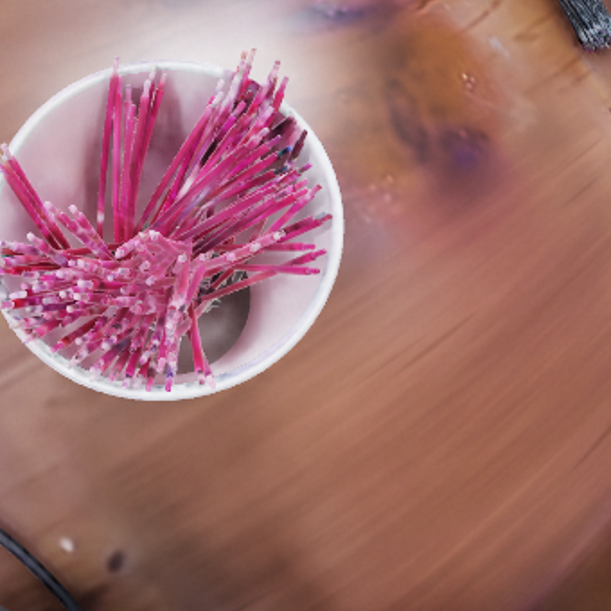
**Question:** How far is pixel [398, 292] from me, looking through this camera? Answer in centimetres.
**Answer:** Around 21.0 cm.

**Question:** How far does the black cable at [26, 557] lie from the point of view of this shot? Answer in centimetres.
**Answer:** Around 16.0 cm.

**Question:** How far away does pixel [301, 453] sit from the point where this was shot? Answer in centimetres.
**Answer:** Around 19.1 cm.

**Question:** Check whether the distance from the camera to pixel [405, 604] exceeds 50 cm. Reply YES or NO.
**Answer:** NO.

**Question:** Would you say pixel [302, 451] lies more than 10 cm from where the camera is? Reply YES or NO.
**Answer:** YES.

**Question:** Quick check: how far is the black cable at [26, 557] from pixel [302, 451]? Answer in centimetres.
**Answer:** Around 9.9 cm.

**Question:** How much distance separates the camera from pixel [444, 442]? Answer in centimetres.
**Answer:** Around 20.3 cm.

